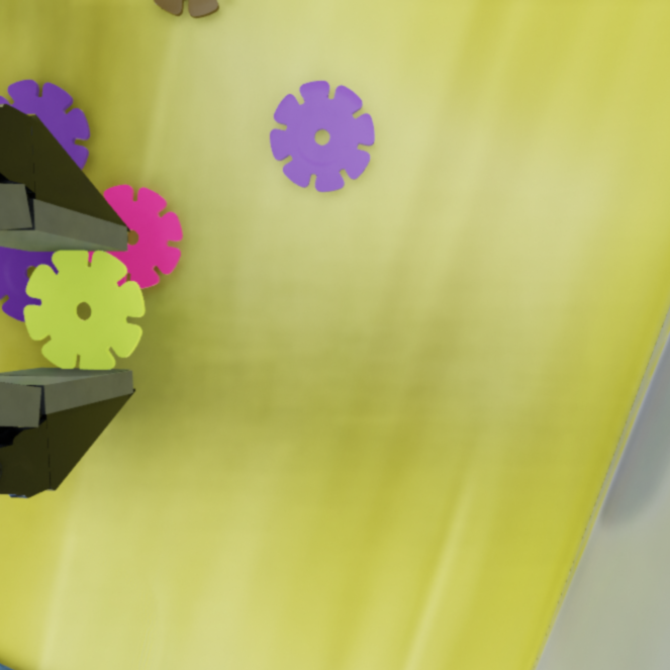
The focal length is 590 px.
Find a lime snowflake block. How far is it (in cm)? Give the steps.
Position in the image: (97, 345)
Endpoints: (24, 310), (144, 310)
Size in pixels = 144 - 24 = 120 px
Actual size ~ 3.3 cm
Distance from the camera = focal length * actual size / size in pixels = 590 * 3.3 / 120 = 16.2 cm
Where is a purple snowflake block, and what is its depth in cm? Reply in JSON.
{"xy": [292, 140], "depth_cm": 18.4}
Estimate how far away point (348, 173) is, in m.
0.18
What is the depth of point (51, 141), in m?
0.12
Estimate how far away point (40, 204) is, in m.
0.12
